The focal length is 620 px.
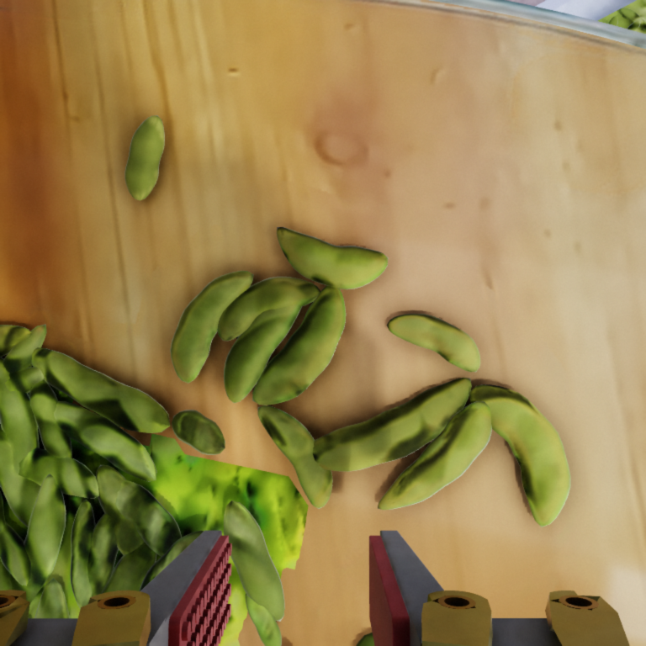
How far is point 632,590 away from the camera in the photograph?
20.7 centimetres

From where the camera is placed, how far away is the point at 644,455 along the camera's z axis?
8.24 inches

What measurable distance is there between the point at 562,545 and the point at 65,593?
17.0 centimetres

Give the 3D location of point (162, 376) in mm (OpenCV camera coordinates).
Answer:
(-61, 20, 235)

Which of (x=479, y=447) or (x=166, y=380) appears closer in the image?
(x=479, y=447)

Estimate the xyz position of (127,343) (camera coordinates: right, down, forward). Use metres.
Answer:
(-0.075, 0.008, 0.238)

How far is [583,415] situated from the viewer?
0.213 m

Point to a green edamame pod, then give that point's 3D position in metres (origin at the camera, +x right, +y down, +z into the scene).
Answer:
(148,172), at (-0.066, -0.057, 0.234)

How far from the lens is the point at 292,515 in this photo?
0.721 feet

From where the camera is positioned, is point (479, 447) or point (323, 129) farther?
point (323, 129)

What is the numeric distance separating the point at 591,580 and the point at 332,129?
18.2 centimetres

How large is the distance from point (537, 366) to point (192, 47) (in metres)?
0.177

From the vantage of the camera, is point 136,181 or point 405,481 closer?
point 405,481

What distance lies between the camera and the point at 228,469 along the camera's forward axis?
0.227 meters

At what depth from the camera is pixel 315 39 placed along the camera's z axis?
0.771ft

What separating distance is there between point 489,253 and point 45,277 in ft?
0.558

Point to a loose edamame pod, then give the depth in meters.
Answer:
(415, 486), 0.211 meters

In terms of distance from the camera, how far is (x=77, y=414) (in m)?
0.229

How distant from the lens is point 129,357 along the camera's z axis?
0.238 m
